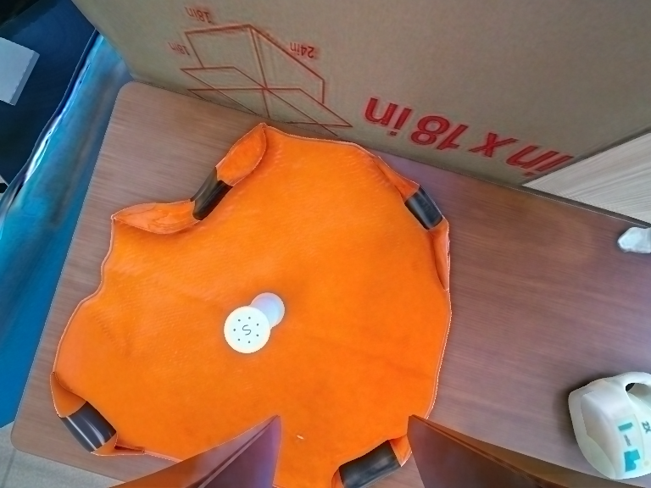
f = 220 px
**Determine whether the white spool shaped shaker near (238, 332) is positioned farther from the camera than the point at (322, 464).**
no

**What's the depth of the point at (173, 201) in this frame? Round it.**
approx. 19 cm

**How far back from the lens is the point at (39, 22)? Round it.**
approx. 42 cm

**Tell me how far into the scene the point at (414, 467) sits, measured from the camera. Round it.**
approx. 18 cm

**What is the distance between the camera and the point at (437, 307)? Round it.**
approx. 18 cm

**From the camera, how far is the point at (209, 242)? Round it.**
approx. 19 cm

